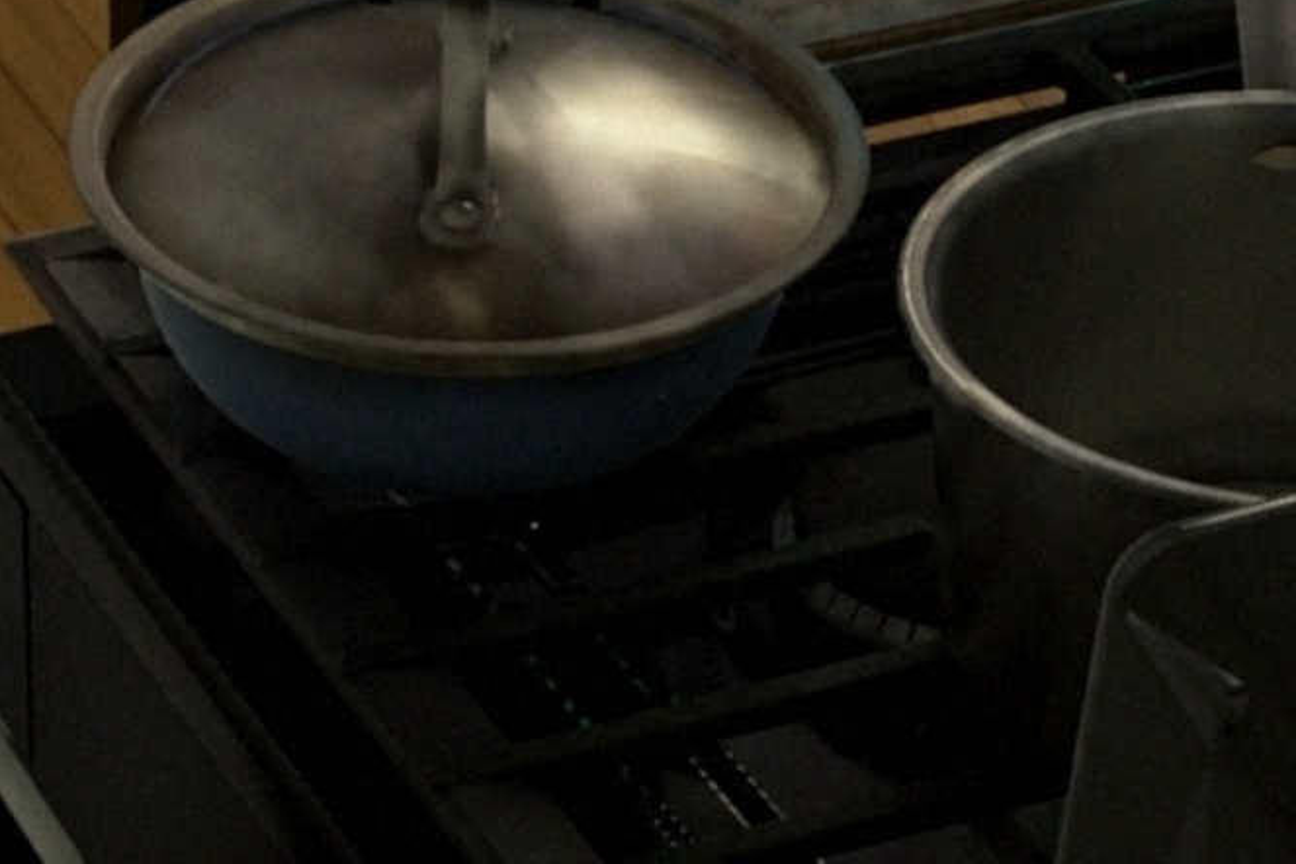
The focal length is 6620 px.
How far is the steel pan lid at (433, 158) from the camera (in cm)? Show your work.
True size ≈ 19.6 cm
Edges: (66, 158), (869, 158)
Apparent size = 869 - 66 = 803 px
Depth = focal length · true size / apparent size = 6620 · 19.6 / 803 = 161.6 cm
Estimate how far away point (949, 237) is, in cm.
154.0
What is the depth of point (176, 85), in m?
1.655
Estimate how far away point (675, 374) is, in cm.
158.5
